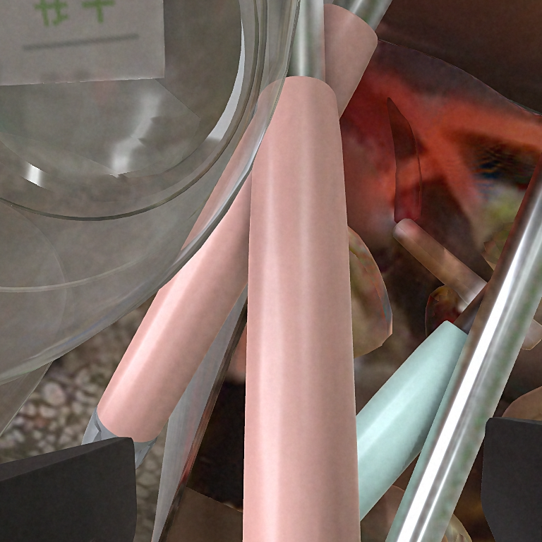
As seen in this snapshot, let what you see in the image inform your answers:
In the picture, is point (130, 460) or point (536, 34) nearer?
point (130, 460)

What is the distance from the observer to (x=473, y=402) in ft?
0.47

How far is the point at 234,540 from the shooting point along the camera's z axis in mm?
293

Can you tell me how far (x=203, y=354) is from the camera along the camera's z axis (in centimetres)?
16.3

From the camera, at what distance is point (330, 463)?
94 millimetres

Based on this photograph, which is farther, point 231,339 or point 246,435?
point 231,339

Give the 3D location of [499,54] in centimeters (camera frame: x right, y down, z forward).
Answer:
(13.3, -12.6, 26.8)

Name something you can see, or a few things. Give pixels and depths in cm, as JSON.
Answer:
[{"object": "green handled brush", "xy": [511, 281], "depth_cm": 14.2}, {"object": "pink handled brush", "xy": [289, 414], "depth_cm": 9.5}]

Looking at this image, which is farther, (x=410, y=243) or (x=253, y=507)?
(x=410, y=243)

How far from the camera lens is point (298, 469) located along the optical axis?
3.64 inches

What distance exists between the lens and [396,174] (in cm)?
28.4

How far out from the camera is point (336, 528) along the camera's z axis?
9.2cm

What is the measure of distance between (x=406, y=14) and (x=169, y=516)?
30.2 centimetres

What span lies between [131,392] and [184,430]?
4.63 inches

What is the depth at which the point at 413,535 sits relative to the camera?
0.483 feet

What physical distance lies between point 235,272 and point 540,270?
0.10m

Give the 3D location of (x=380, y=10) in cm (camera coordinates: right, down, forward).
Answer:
(3.3, -7.8, 13.7)
